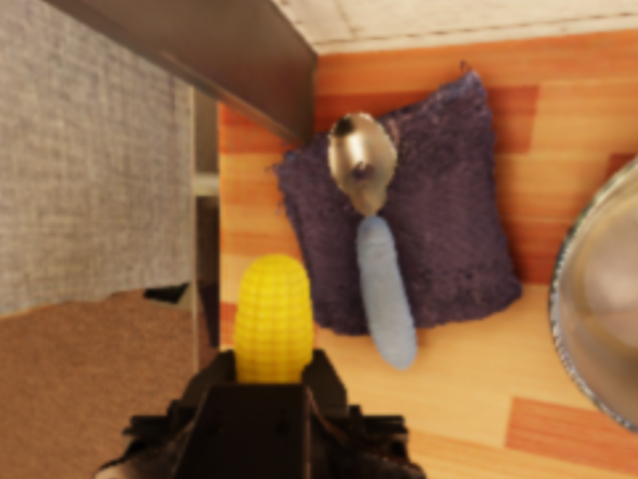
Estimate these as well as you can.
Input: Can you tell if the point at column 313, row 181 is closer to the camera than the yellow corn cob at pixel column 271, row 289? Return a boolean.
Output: false
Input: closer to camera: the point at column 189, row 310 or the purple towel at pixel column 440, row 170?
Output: the purple towel at pixel column 440, row 170
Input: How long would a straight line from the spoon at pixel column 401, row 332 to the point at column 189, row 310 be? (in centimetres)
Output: around 77.4 cm
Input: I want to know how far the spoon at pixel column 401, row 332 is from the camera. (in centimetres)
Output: around 19.4 cm
